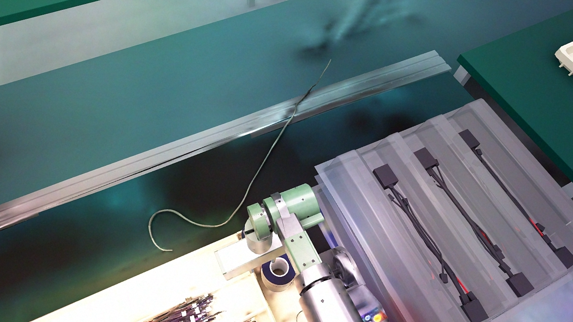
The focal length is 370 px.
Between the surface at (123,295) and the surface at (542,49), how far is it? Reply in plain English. Best guess: 1.676 m.
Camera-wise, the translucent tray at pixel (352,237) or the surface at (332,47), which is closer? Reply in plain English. the translucent tray at pixel (352,237)
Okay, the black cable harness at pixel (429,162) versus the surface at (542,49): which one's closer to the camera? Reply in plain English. Looks like the black cable harness at pixel (429,162).
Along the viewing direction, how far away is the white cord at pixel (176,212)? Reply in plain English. Somewhere near 1.000 m.
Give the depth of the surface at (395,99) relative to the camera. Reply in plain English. Maybe 1.270 m.
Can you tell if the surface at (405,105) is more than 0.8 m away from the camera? Yes
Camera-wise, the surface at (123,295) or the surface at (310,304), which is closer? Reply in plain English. The nearer one is the surface at (310,304).
